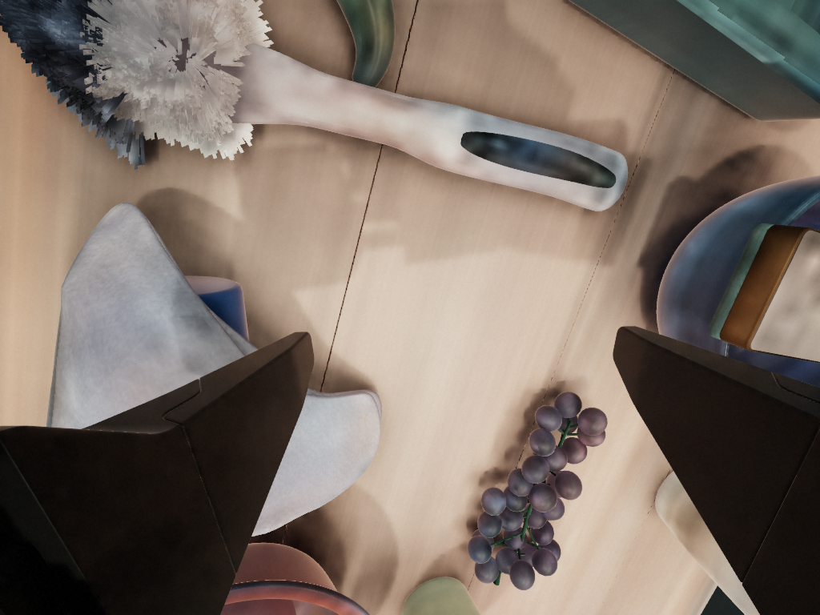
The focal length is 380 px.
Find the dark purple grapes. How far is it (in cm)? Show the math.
Location: (509, 516)
Opposite edges: (504, 573), (571, 391)
Size in the image = sqrt((571 - 504)^2 + (573 - 391)^2) = 194 px
Real size: about 13.6 cm
Depth = focal length * real size / size in the image = 380 * 13.6 / 194 = 26.6 cm
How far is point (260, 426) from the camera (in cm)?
8.2
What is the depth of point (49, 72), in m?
0.12
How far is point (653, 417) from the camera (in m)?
0.09
